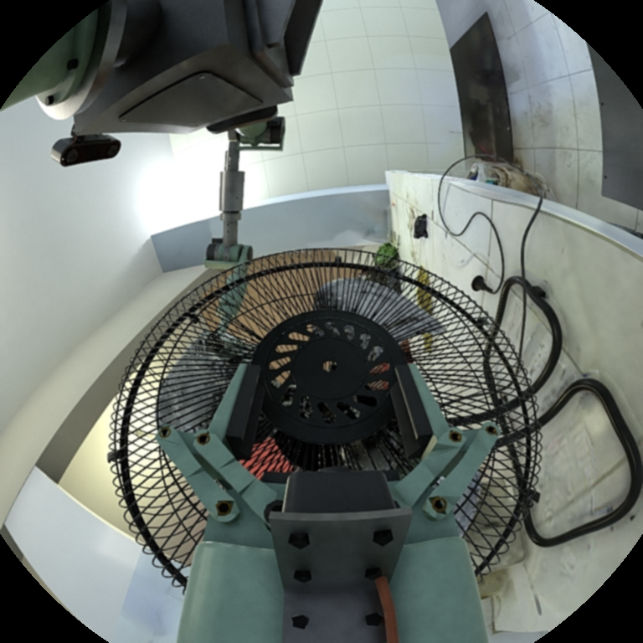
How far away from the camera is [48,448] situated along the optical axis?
1.944ft

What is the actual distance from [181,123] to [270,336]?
0.393 meters

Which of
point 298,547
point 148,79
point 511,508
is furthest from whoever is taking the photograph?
point 511,508

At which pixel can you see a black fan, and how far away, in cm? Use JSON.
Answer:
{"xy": [607, 403], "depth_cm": 12.9}

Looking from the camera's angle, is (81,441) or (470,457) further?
(81,441)

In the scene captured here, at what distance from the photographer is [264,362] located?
19.0cm

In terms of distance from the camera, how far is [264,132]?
0.572m

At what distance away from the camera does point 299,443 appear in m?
0.151

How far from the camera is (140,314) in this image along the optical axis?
4.937ft

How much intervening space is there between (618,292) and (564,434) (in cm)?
17.7

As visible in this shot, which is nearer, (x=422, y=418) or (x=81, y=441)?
(x=422, y=418)

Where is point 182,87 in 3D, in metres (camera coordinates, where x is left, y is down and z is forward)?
(0.153, -0.256, 0.181)

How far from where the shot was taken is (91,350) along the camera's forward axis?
1.199 meters

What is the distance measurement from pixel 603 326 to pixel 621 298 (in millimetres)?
38

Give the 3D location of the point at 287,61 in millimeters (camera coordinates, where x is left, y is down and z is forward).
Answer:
(50, -381, 254)

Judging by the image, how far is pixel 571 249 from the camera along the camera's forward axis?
19.1 cm

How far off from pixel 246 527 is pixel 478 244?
56.1cm

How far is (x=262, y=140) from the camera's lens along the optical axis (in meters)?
0.594
